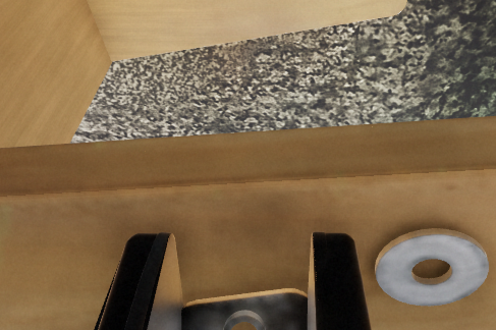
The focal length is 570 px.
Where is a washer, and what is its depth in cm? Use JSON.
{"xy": [425, 242], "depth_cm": 9.5}
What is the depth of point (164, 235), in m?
0.08
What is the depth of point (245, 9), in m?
0.80
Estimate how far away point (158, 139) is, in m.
0.11
